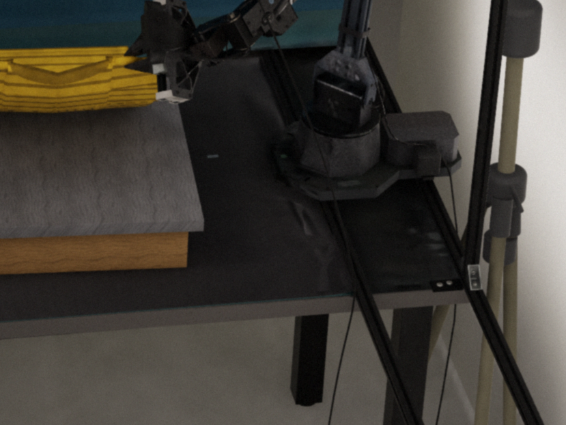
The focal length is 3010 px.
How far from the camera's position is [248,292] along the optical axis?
4.522 metres

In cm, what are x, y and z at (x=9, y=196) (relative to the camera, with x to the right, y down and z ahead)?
(-41.0, -2.4, 452.3)

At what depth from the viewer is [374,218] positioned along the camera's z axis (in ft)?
15.454

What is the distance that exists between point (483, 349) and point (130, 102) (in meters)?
0.661

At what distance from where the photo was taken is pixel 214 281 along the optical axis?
4.540 metres

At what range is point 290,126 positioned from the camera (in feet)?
15.889

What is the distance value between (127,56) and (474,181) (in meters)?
0.548

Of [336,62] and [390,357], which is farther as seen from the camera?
[336,62]

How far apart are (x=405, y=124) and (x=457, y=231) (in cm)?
20.1

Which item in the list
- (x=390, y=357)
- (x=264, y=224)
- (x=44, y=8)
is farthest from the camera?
(x=44, y=8)

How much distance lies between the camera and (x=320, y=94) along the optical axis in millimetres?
4722

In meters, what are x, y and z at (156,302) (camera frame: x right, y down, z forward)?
(-0.189, 0.134, 4.487)

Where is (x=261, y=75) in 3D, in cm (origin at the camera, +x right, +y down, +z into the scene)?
(-3.5, -22.9, 504.4)

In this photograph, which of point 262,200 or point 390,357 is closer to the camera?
point 390,357

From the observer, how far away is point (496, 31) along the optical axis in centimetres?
431.0

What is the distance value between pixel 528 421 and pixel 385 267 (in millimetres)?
438

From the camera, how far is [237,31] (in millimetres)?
4337

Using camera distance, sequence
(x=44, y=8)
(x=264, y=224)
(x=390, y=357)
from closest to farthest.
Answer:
(x=390, y=357), (x=264, y=224), (x=44, y=8)

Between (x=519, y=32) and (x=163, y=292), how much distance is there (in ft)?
2.159

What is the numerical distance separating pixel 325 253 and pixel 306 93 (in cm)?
47.8

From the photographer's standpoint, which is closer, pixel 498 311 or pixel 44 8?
pixel 498 311

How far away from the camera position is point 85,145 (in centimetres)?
465.4

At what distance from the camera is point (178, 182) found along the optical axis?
15.030ft
